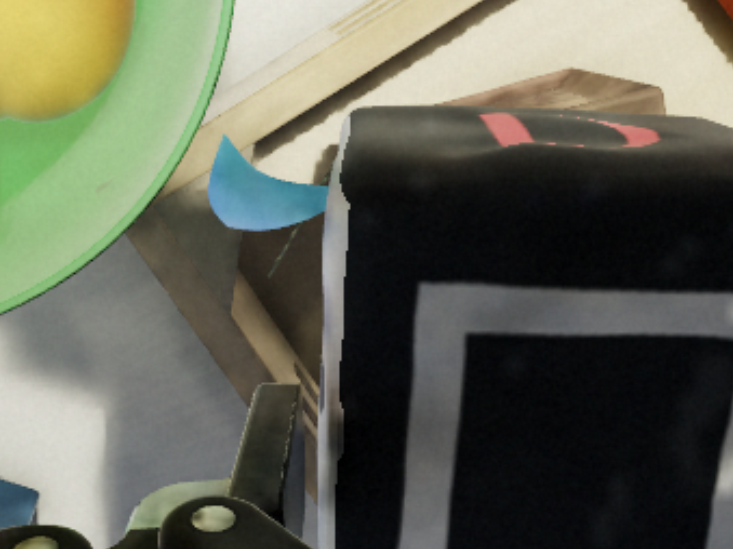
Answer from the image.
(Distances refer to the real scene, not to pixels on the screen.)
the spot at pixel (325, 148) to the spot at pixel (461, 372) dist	135 mm.
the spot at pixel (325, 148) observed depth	270 mm.
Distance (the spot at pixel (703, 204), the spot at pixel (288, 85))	100 mm.
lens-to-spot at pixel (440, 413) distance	149 mm.
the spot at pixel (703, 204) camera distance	144 mm.
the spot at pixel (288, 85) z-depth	215 mm.
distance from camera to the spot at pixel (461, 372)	147 mm.
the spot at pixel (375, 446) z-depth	152 mm.
